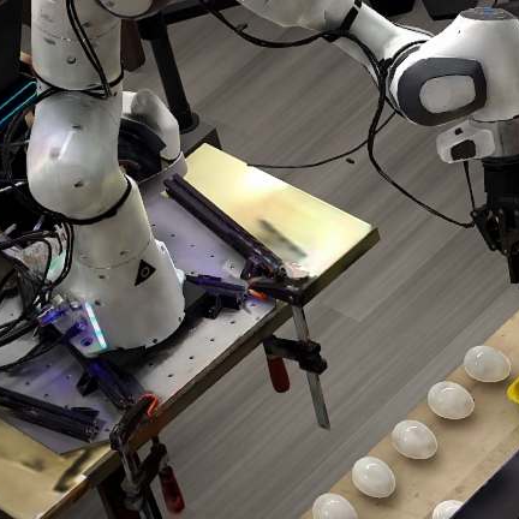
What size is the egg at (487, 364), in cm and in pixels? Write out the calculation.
Actual span ~ 5.9 cm
Endpoints: (464, 364), (509, 364)
Span in the image = 509 - 464 = 45 px
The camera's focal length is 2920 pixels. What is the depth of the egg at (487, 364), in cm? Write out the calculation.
Depth = focal length * actual span / span in the image = 2920 * 5.9 / 45 = 382.8 cm
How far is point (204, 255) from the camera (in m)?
4.082
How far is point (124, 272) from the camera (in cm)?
385.1
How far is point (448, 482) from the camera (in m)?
3.654
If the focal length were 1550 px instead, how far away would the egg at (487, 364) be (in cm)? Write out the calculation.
Depth = focal length * actual span / span in the image = 1550 * 5.9 / 45 = 203.2 cm
